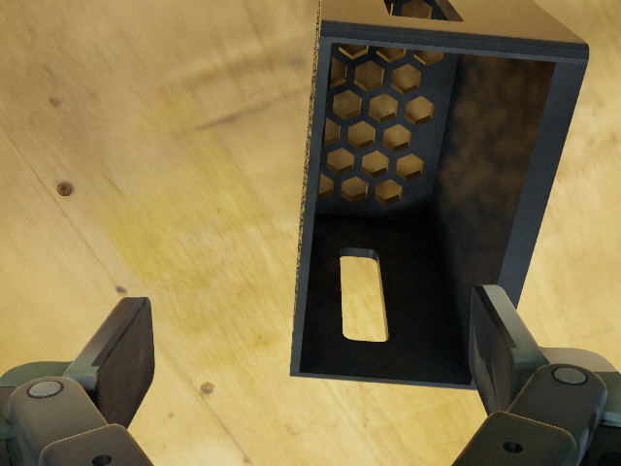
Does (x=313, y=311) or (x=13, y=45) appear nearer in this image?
(x=313, y=311)

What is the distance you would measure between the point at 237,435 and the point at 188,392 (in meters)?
0.048

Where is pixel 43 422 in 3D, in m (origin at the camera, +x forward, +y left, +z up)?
(0.103, 0.040, -0.029)

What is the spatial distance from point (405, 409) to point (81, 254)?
0.226m

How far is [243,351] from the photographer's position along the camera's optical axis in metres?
0.426

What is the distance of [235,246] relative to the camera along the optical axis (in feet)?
1.270

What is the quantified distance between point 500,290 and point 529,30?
0.312 feet

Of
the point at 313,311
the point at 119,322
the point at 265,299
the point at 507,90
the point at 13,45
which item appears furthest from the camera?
the point at 265,299

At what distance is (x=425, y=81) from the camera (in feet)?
1.083

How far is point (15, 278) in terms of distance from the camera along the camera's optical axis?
1.314ft

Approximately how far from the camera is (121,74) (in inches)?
13.33

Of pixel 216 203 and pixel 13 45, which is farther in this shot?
pixel 216 203

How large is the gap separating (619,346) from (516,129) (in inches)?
9.79

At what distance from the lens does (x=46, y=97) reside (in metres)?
0.345

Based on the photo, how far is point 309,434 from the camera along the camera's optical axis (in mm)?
460

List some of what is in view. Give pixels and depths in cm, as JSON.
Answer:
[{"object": "black basket", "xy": [490, 102], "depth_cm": 26.2}]

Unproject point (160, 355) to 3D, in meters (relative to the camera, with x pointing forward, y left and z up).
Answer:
(0.428, 0.094, -0.077)

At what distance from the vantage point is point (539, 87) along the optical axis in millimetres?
208
